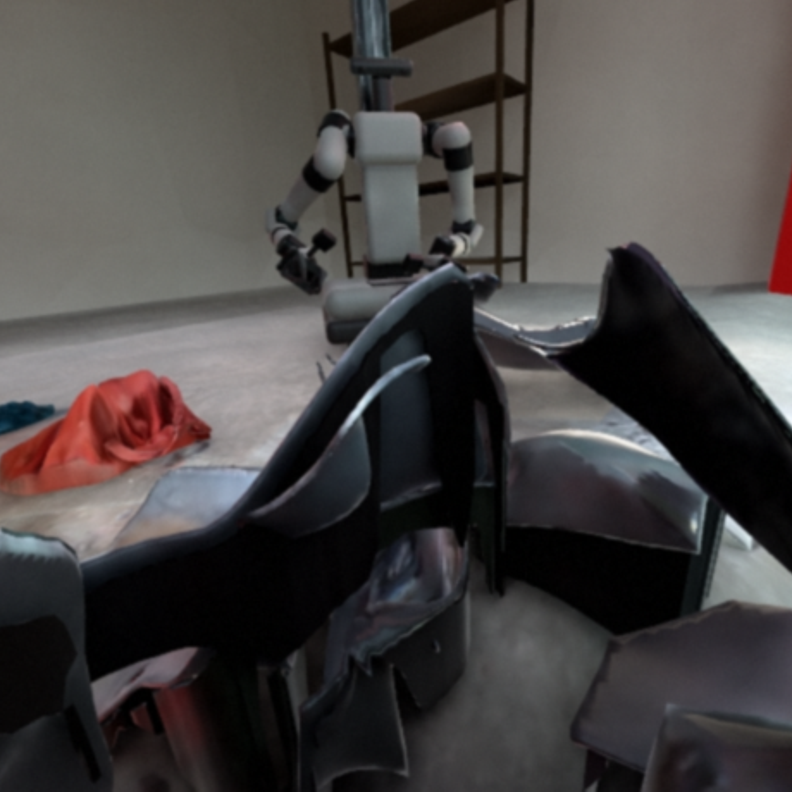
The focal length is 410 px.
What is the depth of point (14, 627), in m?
0.092
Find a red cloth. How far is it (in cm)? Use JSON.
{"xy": [121, 417], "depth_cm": 64.0}
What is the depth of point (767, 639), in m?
0.206
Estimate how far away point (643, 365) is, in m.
0.220
